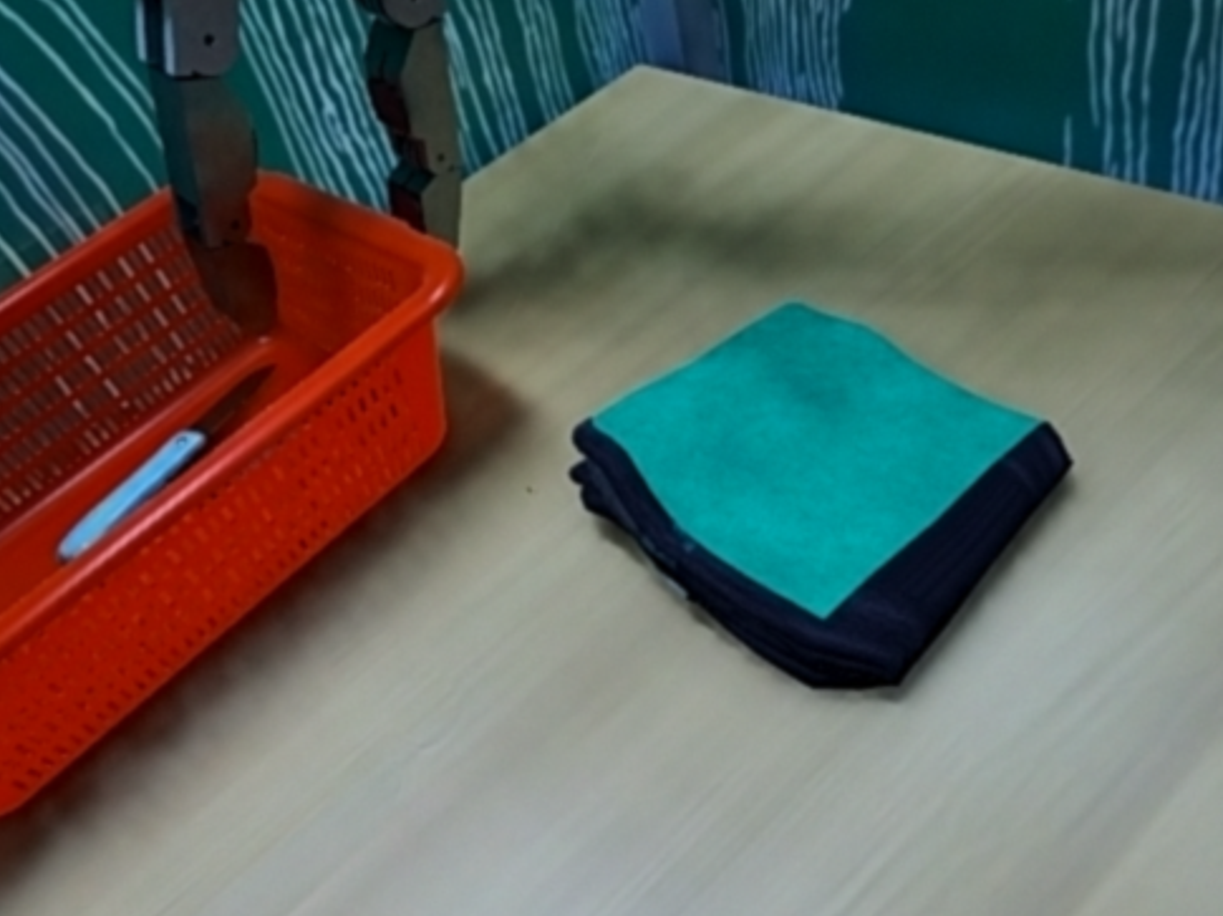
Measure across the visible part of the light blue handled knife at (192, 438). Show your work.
Actual size ≈ 17.1 cm
Edge pixels: (63, 556), (276, 363)
Size in the image = √((276 − 63)² + (556 − 363)²) = 287 px
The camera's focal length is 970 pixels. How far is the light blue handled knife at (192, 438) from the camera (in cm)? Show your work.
Depth = focal length × actual size ÷ size in the image = 970 × 17.1 ÷ 287 = 57.8 cm
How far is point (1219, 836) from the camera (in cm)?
29.6
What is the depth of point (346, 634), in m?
0.45
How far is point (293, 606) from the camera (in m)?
0.47
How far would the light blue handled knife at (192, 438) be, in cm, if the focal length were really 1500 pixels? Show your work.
Depth = focal length × actual size ÷ size in the image = 1500 × 17.1 ÷ 287 = 89.4 cm
